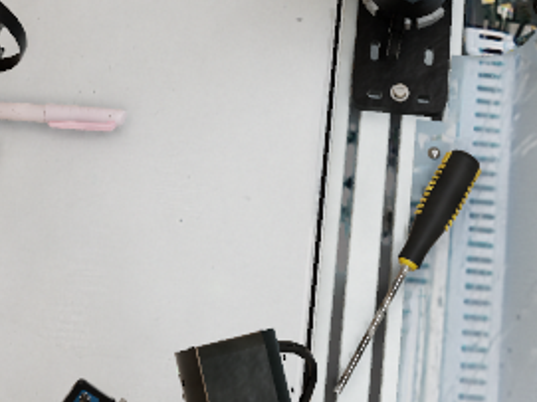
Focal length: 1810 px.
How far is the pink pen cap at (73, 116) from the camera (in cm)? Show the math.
Physical size ≈ 5.6 cm
Opposite edges: (44, 114), (124, 121)
Apparent size = √((124 − 44)² + (121 − 114)²) = 80 px
Distance = focal length × physical size / apparent size = 1810 × 5.6 / 80 = 126.7 cm
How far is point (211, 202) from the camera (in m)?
1.27
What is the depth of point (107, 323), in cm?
122.8
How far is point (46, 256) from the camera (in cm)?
124.3
